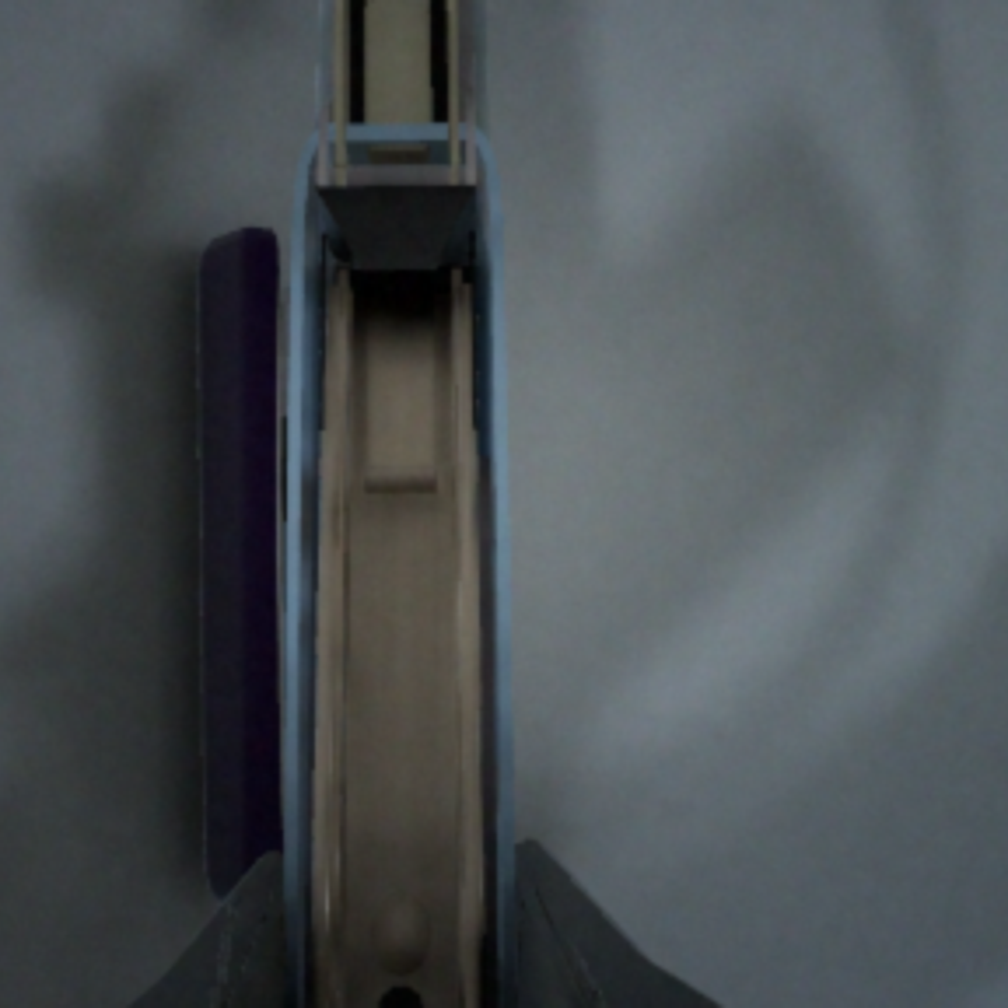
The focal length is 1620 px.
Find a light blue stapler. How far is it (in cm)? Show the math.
Position in the image: (428, 526)
Edges: (287, 504), (506, 504)
Apparent size = 506 − 287 = 219 px
Real size ≈ 1.9 cm
Distance = focal length × real size / apparent size = 1620 × 1.9 / 219 = 14.1 cm
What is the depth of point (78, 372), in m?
0.223
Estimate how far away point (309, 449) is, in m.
0.146
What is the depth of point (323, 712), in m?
0.132
